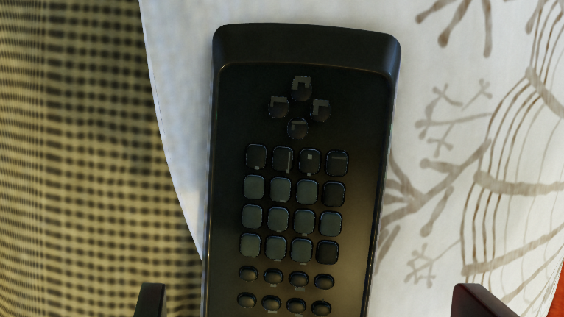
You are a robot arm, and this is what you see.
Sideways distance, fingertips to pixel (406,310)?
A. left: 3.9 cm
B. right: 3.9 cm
B. right: 3.9 cm
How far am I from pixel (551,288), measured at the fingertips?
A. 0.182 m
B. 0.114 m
A. 0.182 m
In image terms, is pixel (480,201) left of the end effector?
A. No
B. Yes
A. No
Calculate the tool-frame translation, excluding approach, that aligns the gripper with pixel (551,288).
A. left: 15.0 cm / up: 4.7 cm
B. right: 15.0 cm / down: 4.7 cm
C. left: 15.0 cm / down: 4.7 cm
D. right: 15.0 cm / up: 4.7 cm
B. right: 15.0 cm / down: 4.7 cm
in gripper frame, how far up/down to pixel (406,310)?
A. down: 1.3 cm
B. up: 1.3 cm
A. down: 1.3 cm
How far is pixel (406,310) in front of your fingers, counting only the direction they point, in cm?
0.9 cm.
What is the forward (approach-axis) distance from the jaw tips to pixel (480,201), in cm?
1.7 cm.
